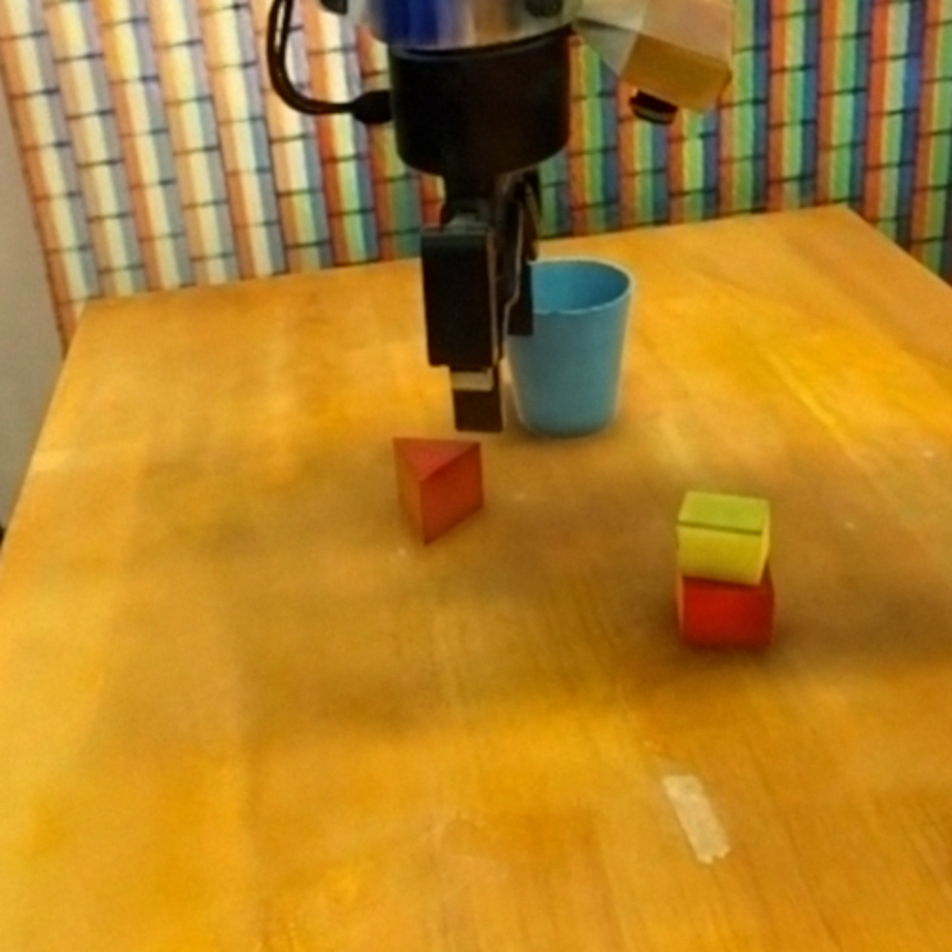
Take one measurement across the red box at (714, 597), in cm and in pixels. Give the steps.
Physical span ≈ 4.0 cm
Edge pixels: (676, 597), (774, 597)
Span in pixels = 774 − 676 = 98 px
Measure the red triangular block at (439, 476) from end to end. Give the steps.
Physical span ≈ 4.8 cm
Edge pixels: (436, 439), (444, 533)
Span in pixels = √((444 − 436)² + (533 − 439)²) = 94 px
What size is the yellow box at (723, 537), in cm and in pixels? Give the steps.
Physical span ≈ 4.0 cm
Edge pixels: (676, 532), (769, 543)
Span in pixels = √((769 − 676)² + (543 − 532)²) = 94 px
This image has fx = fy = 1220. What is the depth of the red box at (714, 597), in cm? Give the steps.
Depth = focal length × physical span / span in pixels = 1220 × 4.0 / 98 = 49.8 cm
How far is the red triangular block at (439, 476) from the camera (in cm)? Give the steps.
Depth = focal length × physical span / span in pixels = 1220 × 4.8 / 94 = 62.3 cm
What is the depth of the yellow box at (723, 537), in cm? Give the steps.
Depth = focal length × physical span / span in pixels = 1220 × 4.0 / 94 = 51.9 cm
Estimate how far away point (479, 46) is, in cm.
47.5
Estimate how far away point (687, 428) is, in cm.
68.9
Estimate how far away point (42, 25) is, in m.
0.956
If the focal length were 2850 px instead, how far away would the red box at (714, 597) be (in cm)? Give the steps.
Depth = focal length × physical span / span in pixels = 2850 × 4.0 / 98 = 116.3 cm
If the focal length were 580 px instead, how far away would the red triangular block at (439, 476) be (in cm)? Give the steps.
Depth = focal length × physical span / span in pixels = 580 × 4.8 / 94 = 29.6 cm
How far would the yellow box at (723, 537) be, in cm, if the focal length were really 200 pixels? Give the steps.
Depth = focal length × physical span / span in pixels = 200 × 4.0 / 94 = 8.5 cm
